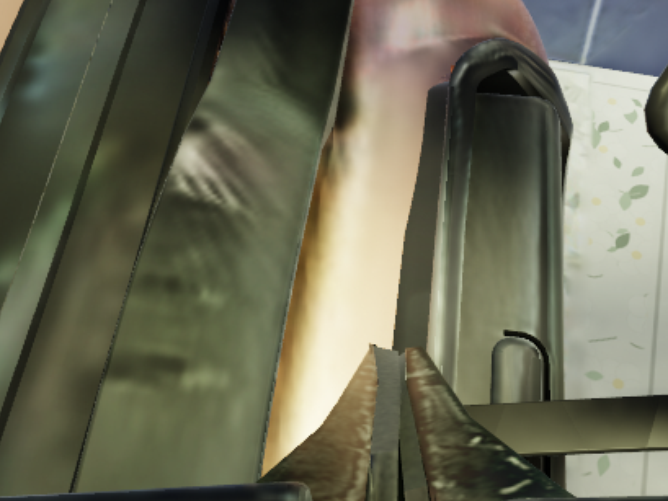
Q1. Work out how far the surface at (102, 190) is from the surface at (71, 8). (in centimetres)
A1. Around 5 centimetres

Q2. quick check: the surface at (71, 8) or the surface at (497, 408) closer to cam?
A2. The surface at (497, 408)

Q3. Let me know whether the surface at (201, 288) is farther from the camera than 30 centimetres. Return a boolean.
A3. False

Q4. which is deeper the surface at (151, 56) or the surface at (307, 478)
A4. The surface at (151, 56)

Q5. Guess how far the surface at (335, 18) is from the lens. (in centimetres)
A5. Around 19 centimetres

Q6. How much distance separates the camera from the surface at (102, 190), in centimetres?
A6. Around 18 centimetres

